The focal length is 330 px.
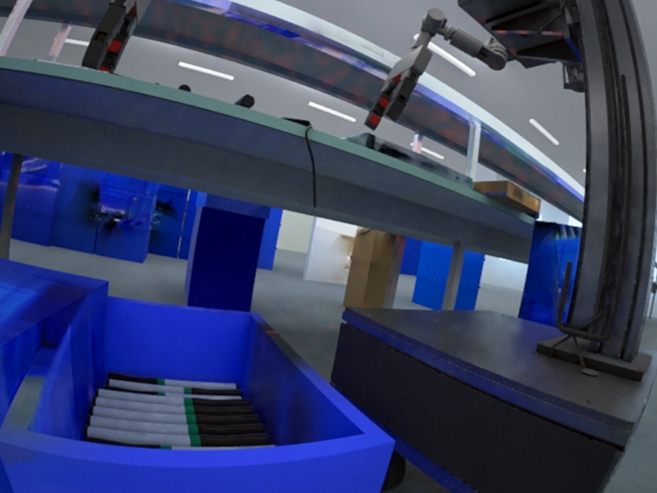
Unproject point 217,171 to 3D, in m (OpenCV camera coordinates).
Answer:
(-0.335, -0.221, 0.939)

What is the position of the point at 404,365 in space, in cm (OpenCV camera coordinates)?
(10.9, 17.6, 46.1)

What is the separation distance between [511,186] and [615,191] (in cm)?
56.1

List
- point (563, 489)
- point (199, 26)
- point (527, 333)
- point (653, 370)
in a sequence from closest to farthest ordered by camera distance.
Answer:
point (563, 489) < point (653, 370) < point (527, 333) < point (199, 26)

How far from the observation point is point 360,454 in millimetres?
317

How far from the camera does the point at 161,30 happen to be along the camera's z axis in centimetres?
114.5

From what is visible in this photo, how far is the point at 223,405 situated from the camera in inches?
24.03

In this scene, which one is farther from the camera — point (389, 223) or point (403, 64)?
point (389, 223)

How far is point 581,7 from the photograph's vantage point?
387mm

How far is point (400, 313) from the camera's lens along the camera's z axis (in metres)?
0.649

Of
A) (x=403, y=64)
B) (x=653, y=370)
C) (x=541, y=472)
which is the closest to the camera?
(x=541, y=472)

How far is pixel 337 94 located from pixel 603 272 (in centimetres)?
148.8

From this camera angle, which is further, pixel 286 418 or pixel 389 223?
pixel 389 223

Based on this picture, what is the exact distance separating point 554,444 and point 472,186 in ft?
2.844

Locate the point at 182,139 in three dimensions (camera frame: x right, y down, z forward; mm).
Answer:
(-434, -307, 878)

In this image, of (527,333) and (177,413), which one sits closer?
(177,413)

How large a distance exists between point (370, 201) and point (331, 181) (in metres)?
0.172

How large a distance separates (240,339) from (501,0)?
101.6 centimetres

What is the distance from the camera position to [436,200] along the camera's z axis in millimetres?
1105

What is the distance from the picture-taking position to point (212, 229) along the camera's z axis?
183.1 cm

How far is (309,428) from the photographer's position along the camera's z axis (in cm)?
46.6

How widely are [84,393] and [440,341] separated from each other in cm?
66.6

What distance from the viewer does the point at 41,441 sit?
0.179 meters
